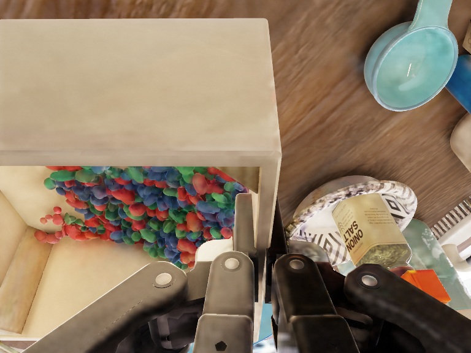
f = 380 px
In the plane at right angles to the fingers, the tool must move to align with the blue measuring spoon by 5.3 inches right and 0.7 inches up.
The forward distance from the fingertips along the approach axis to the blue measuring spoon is 6.5 inches.
